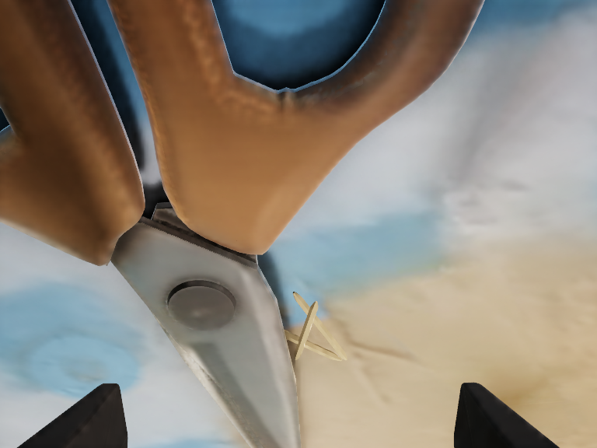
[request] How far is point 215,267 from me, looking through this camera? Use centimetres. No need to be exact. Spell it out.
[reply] Thirteen centimetres
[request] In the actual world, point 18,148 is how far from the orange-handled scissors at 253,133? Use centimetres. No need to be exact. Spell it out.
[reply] Four centimetres
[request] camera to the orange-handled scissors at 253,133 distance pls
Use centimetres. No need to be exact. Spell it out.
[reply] Ten centimetres
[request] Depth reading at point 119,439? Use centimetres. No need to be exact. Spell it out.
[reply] Eleven centimetres
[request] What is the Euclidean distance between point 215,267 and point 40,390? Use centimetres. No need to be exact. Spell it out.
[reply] Seven centimetres
